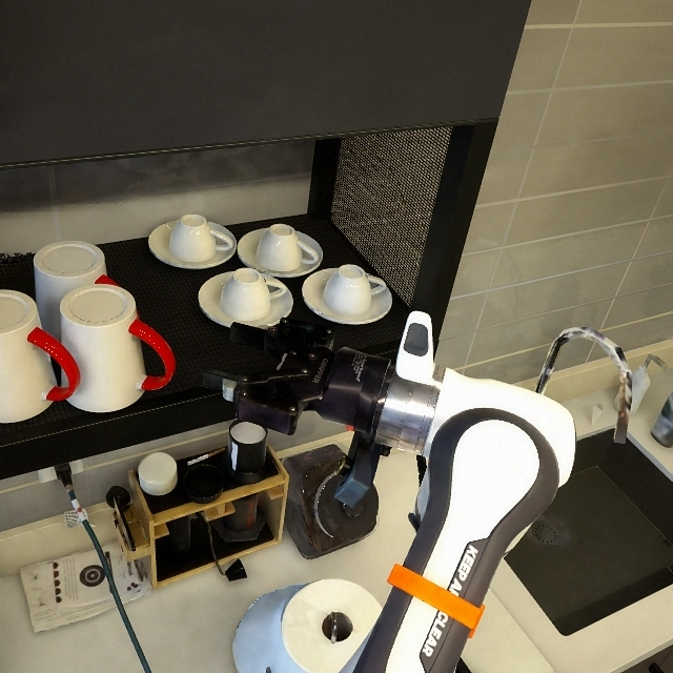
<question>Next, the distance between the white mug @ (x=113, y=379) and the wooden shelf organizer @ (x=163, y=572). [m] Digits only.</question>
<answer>0.72</answer>
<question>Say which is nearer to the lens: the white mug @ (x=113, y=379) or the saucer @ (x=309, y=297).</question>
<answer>white mug</answer>
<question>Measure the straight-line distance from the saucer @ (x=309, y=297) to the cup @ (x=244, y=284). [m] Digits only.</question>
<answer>0.10</answer>
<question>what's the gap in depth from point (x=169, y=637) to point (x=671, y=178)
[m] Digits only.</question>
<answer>0.27</answer>
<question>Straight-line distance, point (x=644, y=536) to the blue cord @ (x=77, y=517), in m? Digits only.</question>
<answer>1.31</answer>
